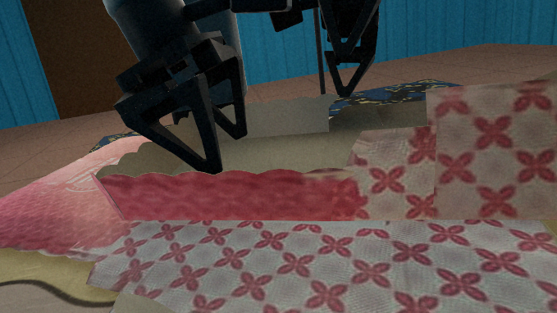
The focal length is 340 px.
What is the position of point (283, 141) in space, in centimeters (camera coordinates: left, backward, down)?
(-0.3, -39.1, -1.8)

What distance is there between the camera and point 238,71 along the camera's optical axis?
328mm

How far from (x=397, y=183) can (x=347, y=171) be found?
3.0 centimetres

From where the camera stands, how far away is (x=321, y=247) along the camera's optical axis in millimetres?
205

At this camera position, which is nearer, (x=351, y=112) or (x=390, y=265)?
(x=390, y=265)

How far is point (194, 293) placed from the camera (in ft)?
0.60

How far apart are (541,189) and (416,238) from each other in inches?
2.86

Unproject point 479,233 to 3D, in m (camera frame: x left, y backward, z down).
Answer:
(-0.107, -0.205, 0.041)

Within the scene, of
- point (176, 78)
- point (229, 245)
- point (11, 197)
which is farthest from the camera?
point (176, 78)

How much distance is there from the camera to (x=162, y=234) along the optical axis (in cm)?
23.6

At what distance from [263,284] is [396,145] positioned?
10.2 cm

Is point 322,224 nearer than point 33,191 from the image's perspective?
Yes

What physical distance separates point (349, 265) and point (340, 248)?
1.4 centimetres

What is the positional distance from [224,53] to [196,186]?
0.453 ft

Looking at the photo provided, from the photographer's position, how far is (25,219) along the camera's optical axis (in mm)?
285

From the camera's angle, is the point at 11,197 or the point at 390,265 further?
the point at 11,197

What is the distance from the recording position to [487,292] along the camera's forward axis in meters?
0.17

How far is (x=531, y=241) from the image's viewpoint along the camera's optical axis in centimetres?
19.6

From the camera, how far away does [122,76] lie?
240mm

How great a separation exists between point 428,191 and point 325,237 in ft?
0.21

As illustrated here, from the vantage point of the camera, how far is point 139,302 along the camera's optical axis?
0.18m

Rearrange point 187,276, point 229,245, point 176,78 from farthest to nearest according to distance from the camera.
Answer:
point 176,78
point 229,245
point 187,276

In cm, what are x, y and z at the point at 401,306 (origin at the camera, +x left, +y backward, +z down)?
(-5.3, -16.4, 6.6)
